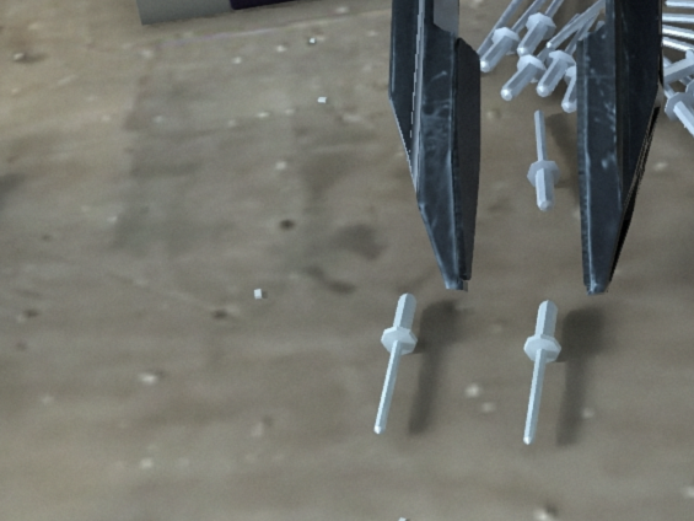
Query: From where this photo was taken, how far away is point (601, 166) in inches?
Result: 16.3 inches
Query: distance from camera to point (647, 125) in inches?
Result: 16.4 inches
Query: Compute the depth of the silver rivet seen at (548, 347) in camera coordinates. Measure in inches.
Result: 16.9 inches
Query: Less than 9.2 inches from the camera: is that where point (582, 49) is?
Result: no
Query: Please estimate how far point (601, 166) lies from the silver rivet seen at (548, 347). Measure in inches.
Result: 1.6 inches
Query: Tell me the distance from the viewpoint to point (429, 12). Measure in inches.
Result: 16.6 inches
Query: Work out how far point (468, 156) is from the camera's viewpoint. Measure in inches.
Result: 16.9 inches
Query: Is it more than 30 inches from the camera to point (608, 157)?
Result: no
